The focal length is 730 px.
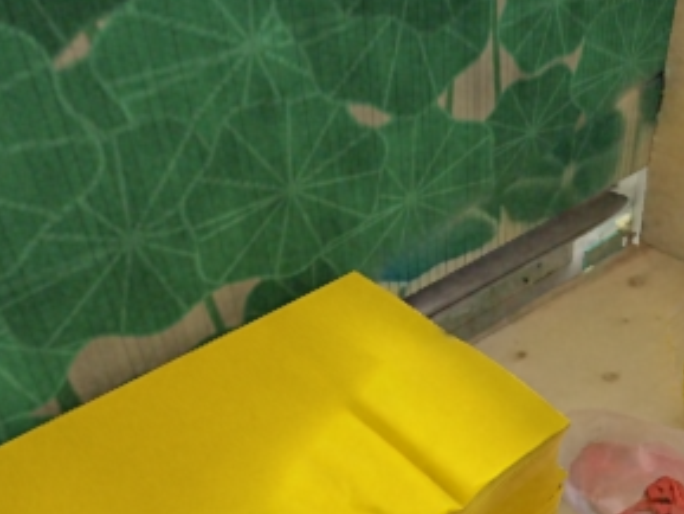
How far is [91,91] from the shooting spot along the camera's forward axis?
524mm

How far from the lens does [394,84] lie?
678mm

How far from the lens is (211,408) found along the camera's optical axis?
0.568 meters

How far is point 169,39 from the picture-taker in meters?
0.541

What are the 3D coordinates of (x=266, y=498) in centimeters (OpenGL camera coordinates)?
(-4.8, -16.0, -48.5)

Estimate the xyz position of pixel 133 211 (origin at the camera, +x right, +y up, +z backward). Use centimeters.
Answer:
(-15.6, 3.3, -57.6)

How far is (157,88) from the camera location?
55.0cm

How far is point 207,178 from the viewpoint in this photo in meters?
0.602

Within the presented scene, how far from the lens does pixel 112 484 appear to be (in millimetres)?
515

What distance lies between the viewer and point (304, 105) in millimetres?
629

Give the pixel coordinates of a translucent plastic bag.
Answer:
(607, 472)

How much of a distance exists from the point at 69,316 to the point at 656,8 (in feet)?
2.467

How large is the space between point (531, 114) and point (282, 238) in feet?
1.095
